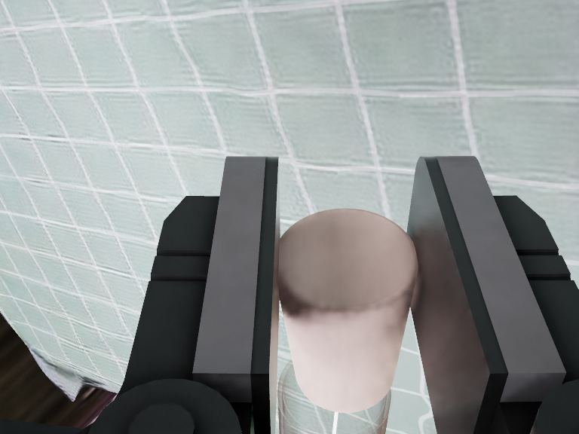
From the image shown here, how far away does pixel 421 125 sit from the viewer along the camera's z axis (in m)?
0.280

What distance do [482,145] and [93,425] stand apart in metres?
0.240

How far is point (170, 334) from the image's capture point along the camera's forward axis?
0.222ft

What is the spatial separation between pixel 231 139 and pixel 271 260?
0.955 feet

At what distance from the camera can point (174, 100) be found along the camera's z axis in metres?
0.365

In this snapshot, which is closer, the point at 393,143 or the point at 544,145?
the point at 544,145

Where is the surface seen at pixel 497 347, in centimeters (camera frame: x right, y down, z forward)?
(1.9, 1.2, 6.1)

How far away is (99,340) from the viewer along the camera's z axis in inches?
24.53

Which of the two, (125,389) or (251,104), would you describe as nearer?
(125,389)

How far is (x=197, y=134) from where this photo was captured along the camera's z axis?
37.2 cm

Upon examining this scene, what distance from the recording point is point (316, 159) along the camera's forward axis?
326 millimetres

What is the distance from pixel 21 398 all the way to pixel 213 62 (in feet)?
1.988

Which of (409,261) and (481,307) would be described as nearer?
(481,307)

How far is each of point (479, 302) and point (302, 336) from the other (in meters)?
0.032

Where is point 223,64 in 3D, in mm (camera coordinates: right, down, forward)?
(-31, -73, 327)

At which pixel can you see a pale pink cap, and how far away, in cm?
(334,307), 8.5 cm

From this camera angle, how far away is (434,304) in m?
0.080

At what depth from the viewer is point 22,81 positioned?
44.0 centimetres
